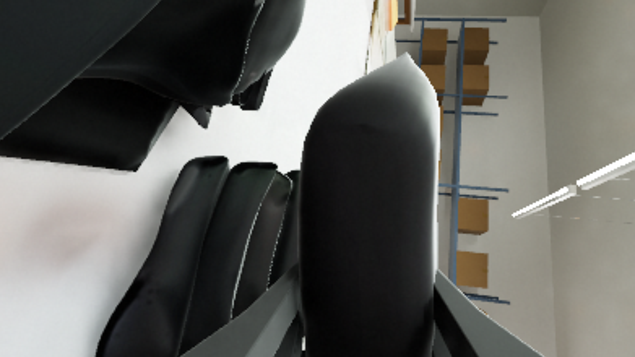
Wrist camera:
What depth would a depth sensor at the camera report for the spot at pixel (202, 346)? No need to be exact.
3 inches
Determine the distance from the spot at pixel (190, 288) to the spot at pixel (202, 346). No need to be exact.
8 inches
Relative to the black pouch at (385, 289), how far back does the spot at pixel (140, 312) sit? No need to be exact.
6 inches
how far behind the spot at pixel (377, 145), depth-wise, is the spot at pixel (190, 288)? No need to be exact.
7 inches
I want to know how far the spot at pixel (164, 283) is from the camera. No need to be exact.
10 inches
Which of the two, the spot at pixel (146, 109) or the spot at pixel (413, 205), is further from the camera?
the spot at pixel (146, 109)
How far apart, point to point, are the black pouch at (385, 289) and the spot at pixel (140, 312)? No need to be exact.
8 inches
